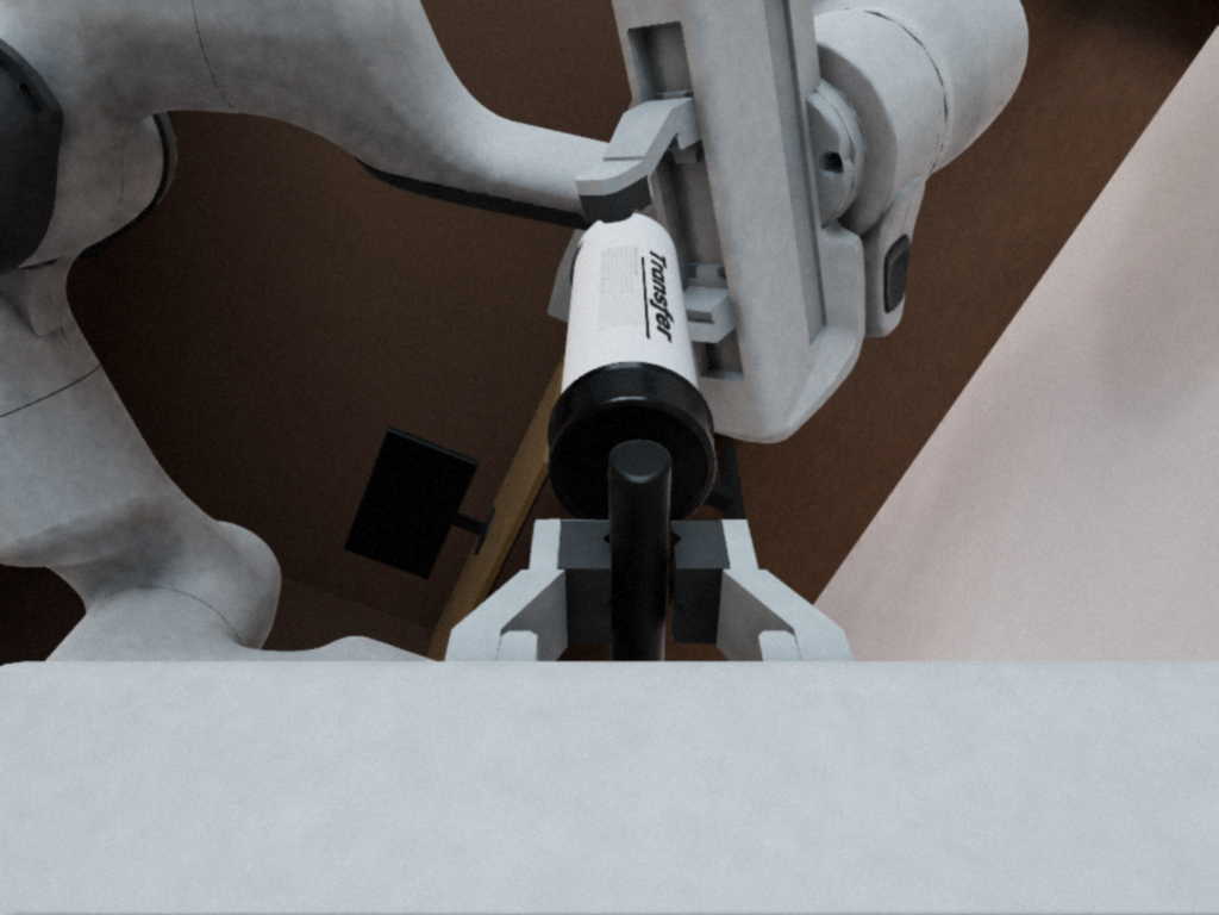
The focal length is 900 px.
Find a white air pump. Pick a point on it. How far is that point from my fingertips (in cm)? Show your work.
Where the fingertips would meet: at (639, 543), depth ≈ 17.8 cm
White air pump: at (632, 347), depth ≈ 21.2 cm
Forward = object depth − fingertip depth = 21.2 − 17.8 = 3.4 cm
Right of the fingertips ≈ -0.1 cm
Down from the fingertips ≈ -4.3 cm
Straight-line distance = √(forward² + right² + down²) = √(3.4² + (-0.1)² + (-4.3)²) = 5.5 cm
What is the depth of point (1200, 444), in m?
0.369
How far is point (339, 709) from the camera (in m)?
0.117
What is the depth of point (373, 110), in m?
0.449
